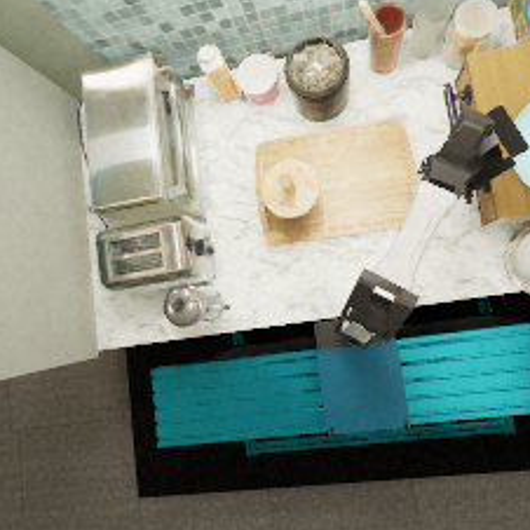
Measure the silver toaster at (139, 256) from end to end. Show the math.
Actual size: about 28.4 cm
Endpoints: (98, 264), (213, 244)
Apparent size = sqrt((213 - 98)^2 + (264 - 244)^2) = 117 px
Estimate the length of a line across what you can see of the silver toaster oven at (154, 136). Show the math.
Actual size: about 27.9 cm
Endpoints: (86, 143), (196, 133)
Apparent size = sqrt((196 - 86)^2 + (143 - 133)^2) = 110 px
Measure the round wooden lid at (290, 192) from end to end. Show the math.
Actual size: about 14.3 cm
Endpoints: (290, 160), (290, 217)
Apparent size = 217 - 160 = 57 px
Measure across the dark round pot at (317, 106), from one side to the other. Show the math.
Actual size: about 15.3 cm
Endpoints: (286, 81), (349, 76)
Apparent size = sqrt((349 - 286)^2 + (81 - 76)^2) = 63 px
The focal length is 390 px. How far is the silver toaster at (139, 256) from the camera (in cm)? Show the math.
Distance from the camera = focal length * actual size / apparent size = 390 * 28.4 / 117 = 94.7 cm
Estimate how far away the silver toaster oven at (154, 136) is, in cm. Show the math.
Distance from the camera = focal length * actual size / apparent size = 390 * 27.9 / 110 = 98.9 cm
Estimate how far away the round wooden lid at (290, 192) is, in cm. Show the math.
Distance from the camera = focal length * actual size / apparent size = 390 * 14.3 / 57 = 97.8 cm
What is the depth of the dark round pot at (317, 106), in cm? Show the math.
Distance from the camera = focal length * actual size / apparent size = 390 * 15.3 / 63 = 94.7 cm
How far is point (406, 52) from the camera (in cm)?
106.5
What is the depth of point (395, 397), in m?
0.98
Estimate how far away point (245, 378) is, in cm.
112.2
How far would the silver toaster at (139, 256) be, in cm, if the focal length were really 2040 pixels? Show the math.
Distance from the camera = focal length * actual size / apparent size = 2040 * 28.4 / 117 = 495.2 cm
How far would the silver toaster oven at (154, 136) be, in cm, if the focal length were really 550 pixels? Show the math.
Distance from the camera = focal length * actual size / apparent size = 550 * 27.9 / 110 = 139.5 cm
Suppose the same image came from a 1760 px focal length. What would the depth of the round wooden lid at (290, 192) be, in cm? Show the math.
Distance from the camera = focal length * actual size / apparent size = 1760 * 14.3 / 57 = 441.5 cm
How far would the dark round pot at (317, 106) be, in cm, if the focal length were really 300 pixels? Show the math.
Distance from the camera = focal length * actual size / apparent size = 300 * 15.3 / 63 = 72.9 cm
